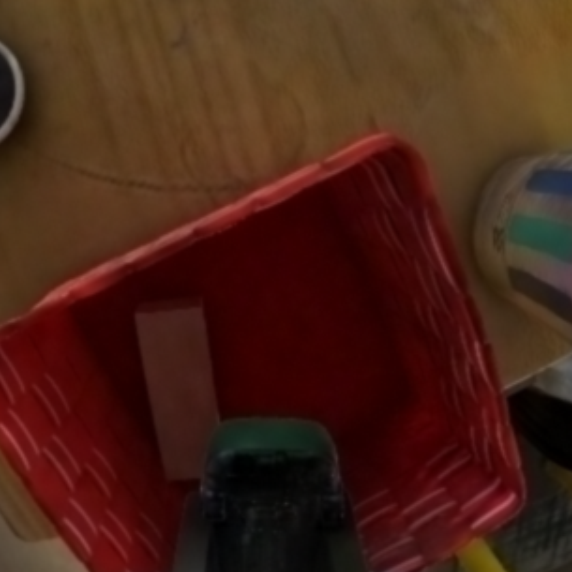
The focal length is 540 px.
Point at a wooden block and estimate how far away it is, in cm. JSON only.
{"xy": [171, 387], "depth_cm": 19.6}
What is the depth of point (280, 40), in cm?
20.1
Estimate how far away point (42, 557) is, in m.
1.227
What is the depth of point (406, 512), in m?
0.166
